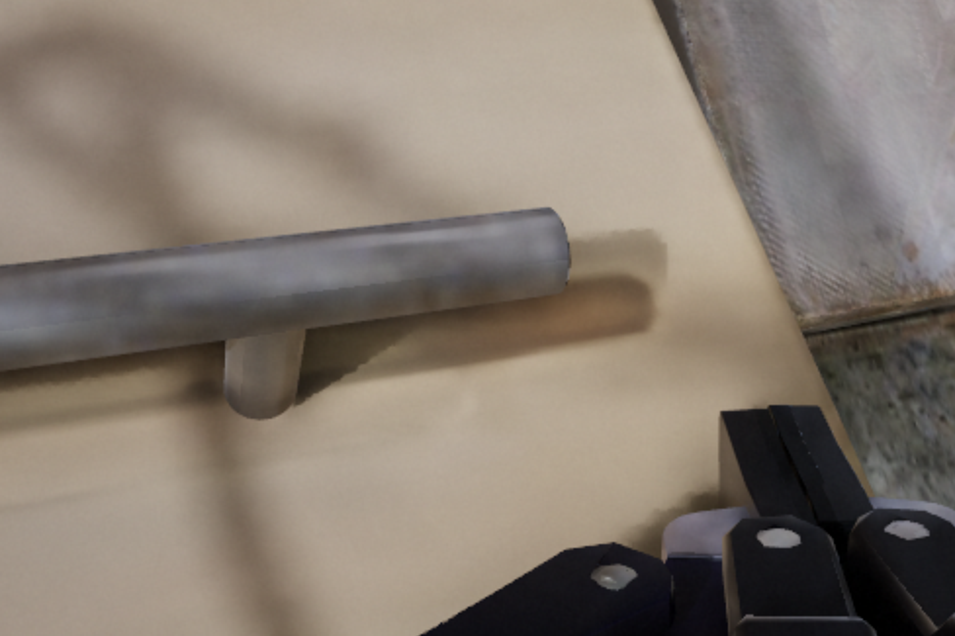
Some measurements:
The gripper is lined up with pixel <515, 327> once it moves 3.6 cm to the left and 1.7 cm up.
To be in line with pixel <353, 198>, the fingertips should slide 6.1 cm to the left.
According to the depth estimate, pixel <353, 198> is 18.5 cm from the camera.
